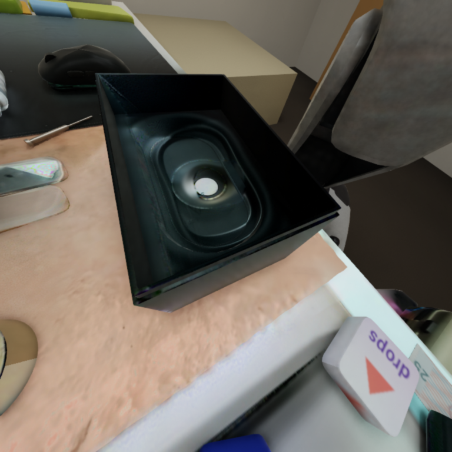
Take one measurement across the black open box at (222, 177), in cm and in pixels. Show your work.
True size ~ 11.4 cm
Edge pixels: (114, 196), (303, 164)
Size in the image = sqrt((303 - 114)**2 + (196 - 164)**2) = 192 px
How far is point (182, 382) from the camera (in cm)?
10.8
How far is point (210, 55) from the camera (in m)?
1.261
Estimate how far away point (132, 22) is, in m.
0.408
